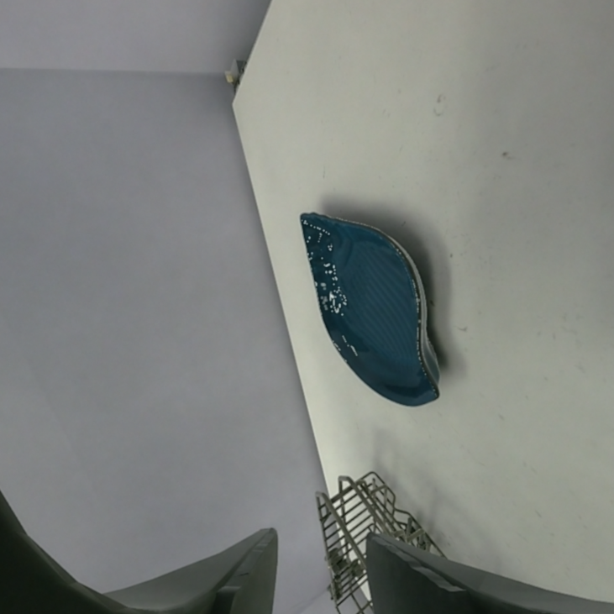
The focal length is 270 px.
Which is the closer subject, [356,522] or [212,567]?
[212,567]

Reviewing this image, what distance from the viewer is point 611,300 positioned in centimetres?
12.5

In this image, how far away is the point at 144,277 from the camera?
0.443 metres

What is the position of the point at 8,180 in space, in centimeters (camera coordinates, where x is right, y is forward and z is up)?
(-39.9, 35.4, 17.0)

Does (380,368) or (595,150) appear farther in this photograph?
(380,368)

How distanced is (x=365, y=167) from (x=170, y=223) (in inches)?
13.99

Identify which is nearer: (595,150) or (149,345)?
(595,150)

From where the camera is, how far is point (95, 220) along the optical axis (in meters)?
0.403

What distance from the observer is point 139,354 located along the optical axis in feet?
1.497

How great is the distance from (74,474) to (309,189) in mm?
573

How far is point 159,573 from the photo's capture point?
1.729 ft

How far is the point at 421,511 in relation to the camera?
0.327 m

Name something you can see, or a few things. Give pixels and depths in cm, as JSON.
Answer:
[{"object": "grey wire dish rack", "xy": [335, 593], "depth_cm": 48.7}, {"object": "blue leaf shaped dish", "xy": [380, 321], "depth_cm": 27.0}]

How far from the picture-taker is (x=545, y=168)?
0.130m

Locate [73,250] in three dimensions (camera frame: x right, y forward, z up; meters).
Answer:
(-0.347, 0.396, 0.084)

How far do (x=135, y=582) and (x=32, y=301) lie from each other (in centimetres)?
54.0

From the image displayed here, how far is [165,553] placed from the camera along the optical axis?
0.527m

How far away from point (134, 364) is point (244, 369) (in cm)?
19.1
